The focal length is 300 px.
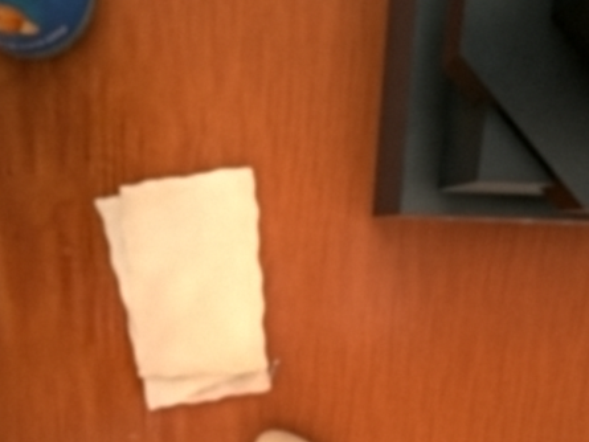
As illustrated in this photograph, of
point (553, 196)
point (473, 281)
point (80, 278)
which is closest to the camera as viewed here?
point (553, 196)

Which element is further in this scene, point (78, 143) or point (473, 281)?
point (473, 281)

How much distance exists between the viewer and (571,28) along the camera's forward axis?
0.345ft

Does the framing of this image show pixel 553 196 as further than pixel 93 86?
No

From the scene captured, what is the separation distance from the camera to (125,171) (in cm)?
14.8

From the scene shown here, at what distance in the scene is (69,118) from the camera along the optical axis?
5.75 inches

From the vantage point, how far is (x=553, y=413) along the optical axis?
170 mm

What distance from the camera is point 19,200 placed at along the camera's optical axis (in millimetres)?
141

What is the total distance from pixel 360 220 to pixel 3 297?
0.647 ft

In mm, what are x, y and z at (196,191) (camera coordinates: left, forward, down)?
(52, 148, -13)

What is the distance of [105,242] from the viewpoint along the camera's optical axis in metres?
0.146

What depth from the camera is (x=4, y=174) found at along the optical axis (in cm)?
14.1

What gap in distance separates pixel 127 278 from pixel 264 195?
8.4cm

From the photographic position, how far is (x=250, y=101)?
15.7 centimetres

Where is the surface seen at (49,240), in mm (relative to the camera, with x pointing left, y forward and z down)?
(132, 142, 11)

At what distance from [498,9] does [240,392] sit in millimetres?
185

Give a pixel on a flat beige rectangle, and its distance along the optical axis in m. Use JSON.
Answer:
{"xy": [201, 332], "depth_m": 0.146}

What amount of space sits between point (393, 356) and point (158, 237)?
0.142 metres

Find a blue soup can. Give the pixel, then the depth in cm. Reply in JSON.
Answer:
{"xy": [17, 7], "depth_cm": 11.9}
